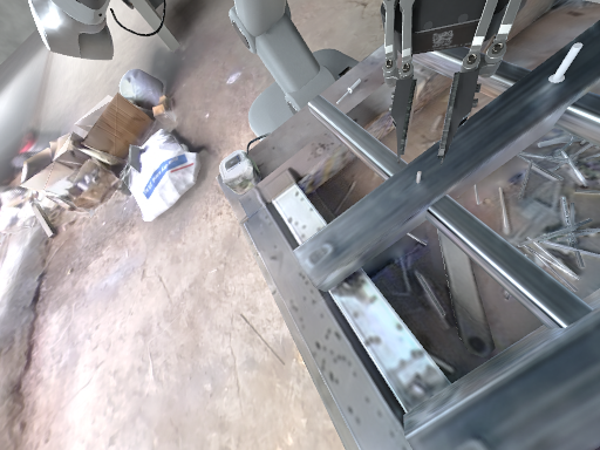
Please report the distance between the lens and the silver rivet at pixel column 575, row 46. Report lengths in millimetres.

154

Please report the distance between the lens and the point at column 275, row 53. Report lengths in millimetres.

867

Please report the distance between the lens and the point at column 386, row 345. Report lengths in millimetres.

188

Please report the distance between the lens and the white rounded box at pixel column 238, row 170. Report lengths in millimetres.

343

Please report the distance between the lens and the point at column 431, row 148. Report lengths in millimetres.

192

